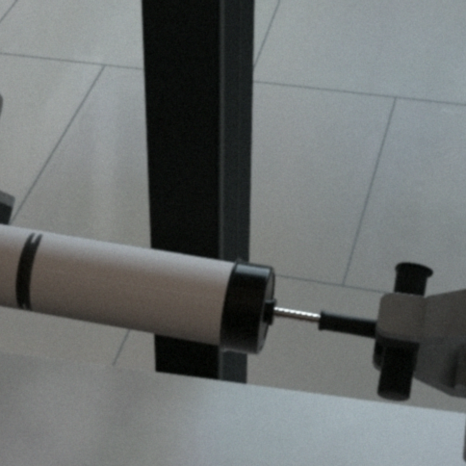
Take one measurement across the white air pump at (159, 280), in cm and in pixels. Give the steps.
Real span: about 3.4 cm
Opposite edges: (152, 333), (163, 251)
Span in the image = sqrt((163 - 152)^2 + (333 - 251)^2) = 83 px
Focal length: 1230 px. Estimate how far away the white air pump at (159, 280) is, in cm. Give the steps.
Depth = focal length * real span / span in the image = 1230 * 3.4 / 83 = 50.4 cm
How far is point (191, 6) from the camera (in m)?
0.80
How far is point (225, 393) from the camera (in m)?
0.83
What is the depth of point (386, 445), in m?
0.79
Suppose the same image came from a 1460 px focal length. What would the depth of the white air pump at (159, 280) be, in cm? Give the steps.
Depth = focal length * real span / span in the image = 1460 * 3.4 / 83 = 59.8 cm
